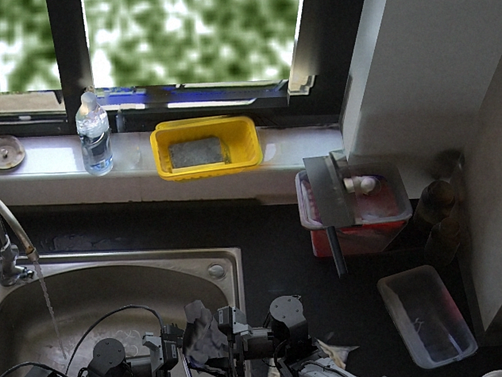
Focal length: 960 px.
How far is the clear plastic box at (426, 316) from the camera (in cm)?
197.5
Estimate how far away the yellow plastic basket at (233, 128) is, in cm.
200.2
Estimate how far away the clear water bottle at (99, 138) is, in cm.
198.9
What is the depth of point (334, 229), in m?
1.873
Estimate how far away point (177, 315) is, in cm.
219.2
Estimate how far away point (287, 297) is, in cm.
166.8
